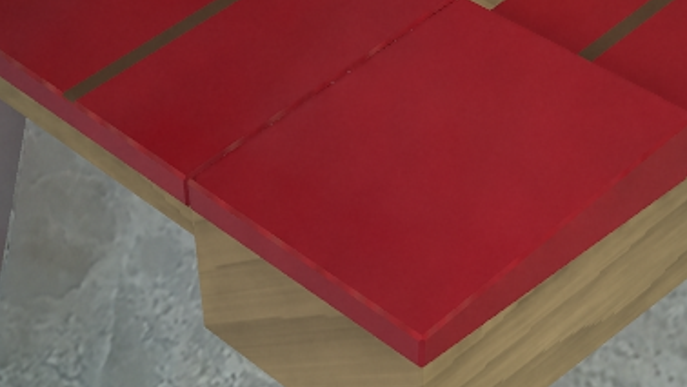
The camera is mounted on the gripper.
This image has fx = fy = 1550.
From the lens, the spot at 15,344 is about 52.9 cm away.
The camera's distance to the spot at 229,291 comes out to 12.6 cm.
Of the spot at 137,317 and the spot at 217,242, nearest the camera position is the spot at 217,242.
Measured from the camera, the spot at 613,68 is 12.8 cm away.
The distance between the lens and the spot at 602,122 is 11.8 cm.
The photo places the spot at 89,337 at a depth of 50.8 cm.
